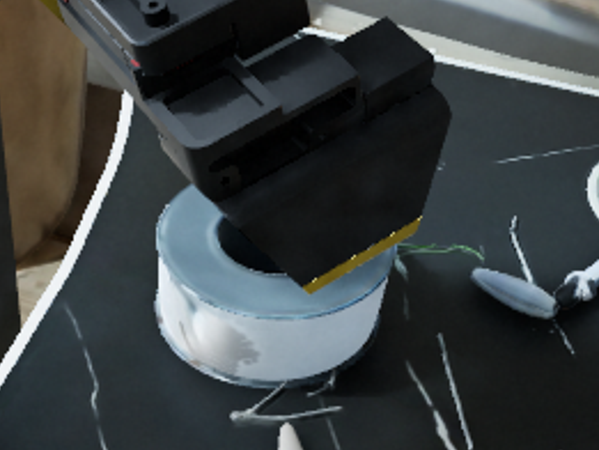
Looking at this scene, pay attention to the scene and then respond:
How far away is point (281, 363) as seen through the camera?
0.470 metres

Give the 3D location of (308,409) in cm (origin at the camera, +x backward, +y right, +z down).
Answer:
(-47.1, 0.3, 6.6)

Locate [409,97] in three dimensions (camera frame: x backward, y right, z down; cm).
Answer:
(-31.6, 2.6, -3.0)

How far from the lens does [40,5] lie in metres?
0.894

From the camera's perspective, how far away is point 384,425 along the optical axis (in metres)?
0.468

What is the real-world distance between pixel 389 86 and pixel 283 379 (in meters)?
0.194

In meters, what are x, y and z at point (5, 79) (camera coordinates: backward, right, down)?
(-0.910, -0.201, -0.100)

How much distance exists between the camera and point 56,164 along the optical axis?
39.83 inches

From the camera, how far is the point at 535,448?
1.524ft

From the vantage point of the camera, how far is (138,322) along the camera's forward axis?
49.9 centimetres

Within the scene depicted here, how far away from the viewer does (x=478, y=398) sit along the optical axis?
0.481 metres

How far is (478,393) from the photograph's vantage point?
0.483 meters

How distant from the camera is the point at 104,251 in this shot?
20.82 inches
